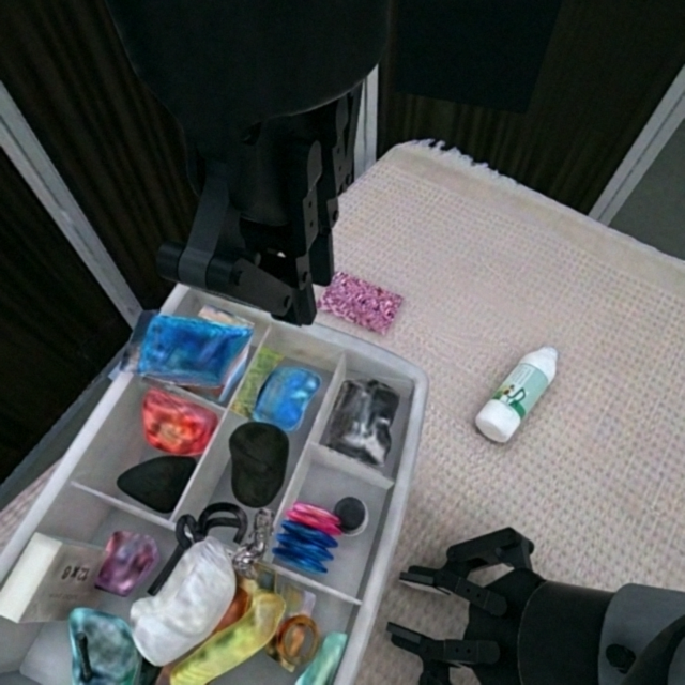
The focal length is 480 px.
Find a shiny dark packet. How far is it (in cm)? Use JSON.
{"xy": [360, 431], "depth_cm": 27.0}
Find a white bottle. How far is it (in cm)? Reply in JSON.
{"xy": [520, 398], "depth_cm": 46.3}
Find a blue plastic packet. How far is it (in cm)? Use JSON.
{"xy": [214, 369], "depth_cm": 25.2}
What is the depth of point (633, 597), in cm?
24.8
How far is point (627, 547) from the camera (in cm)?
43.3
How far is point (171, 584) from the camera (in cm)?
19.1
